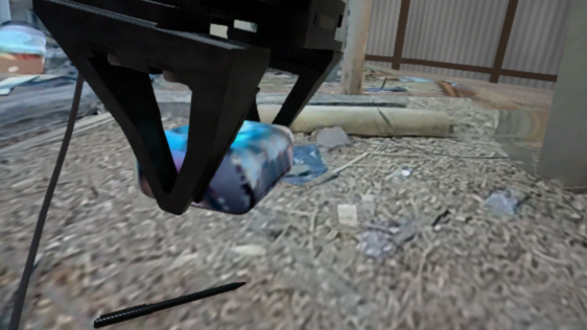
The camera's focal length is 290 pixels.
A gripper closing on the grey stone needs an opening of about 0.09 m.
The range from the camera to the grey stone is 0.72 m.
